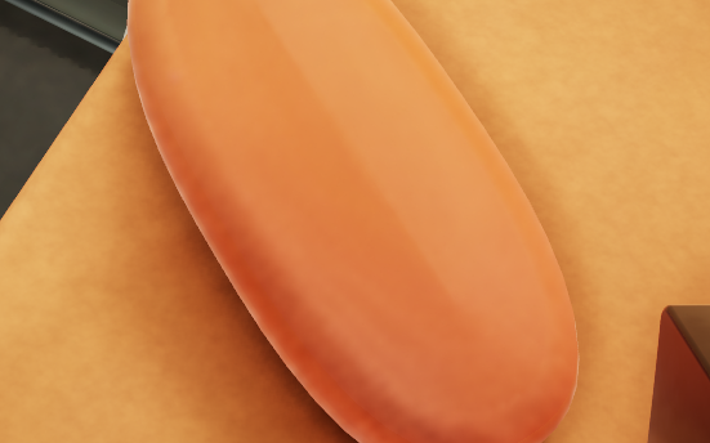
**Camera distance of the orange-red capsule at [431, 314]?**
~145 mm

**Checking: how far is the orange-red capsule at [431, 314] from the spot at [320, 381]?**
~17 mm

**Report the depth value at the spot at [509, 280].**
~149 mm

